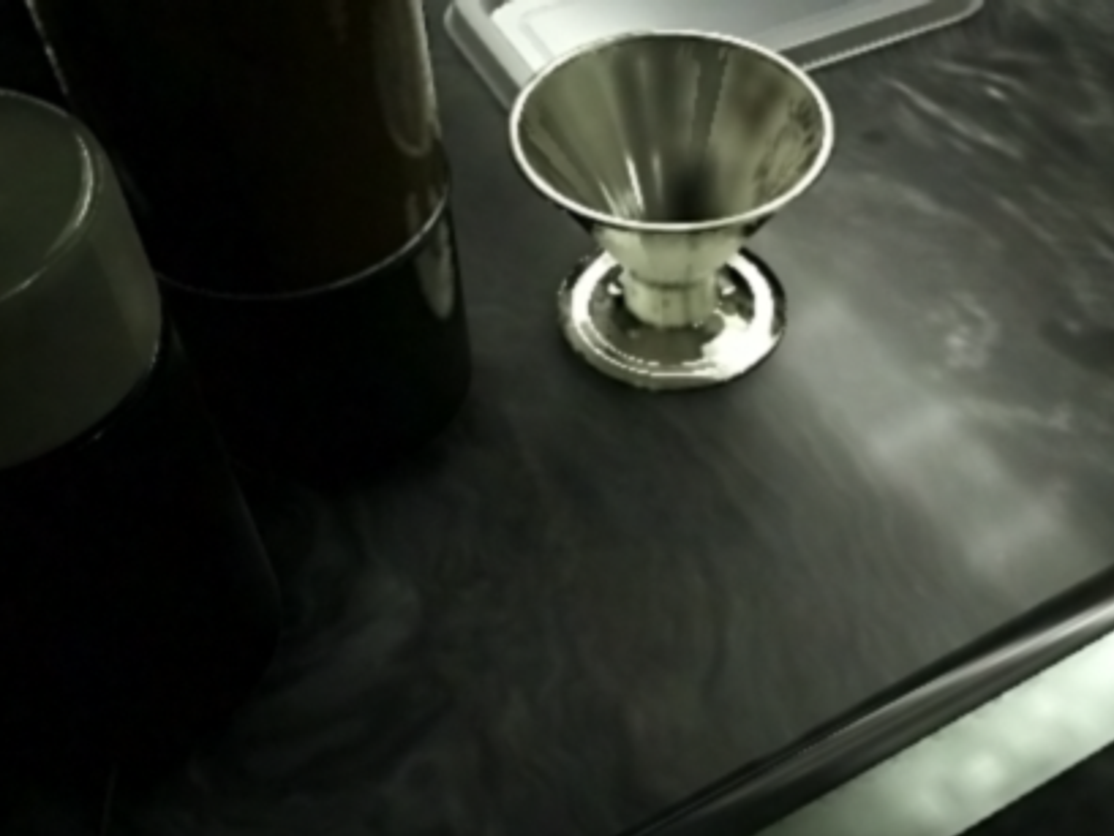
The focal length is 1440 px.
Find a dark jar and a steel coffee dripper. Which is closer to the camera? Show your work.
Dark jar: at (96, 483), depth ~ 34.1 cm
Steel coffee dripper: at (690, 202), depth ~ 52.4 cm
Depths: 34.1 < 52.4
Closer to the camera: dark jar
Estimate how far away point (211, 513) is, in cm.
38.6
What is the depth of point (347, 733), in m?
0.43
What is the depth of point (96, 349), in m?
0.32
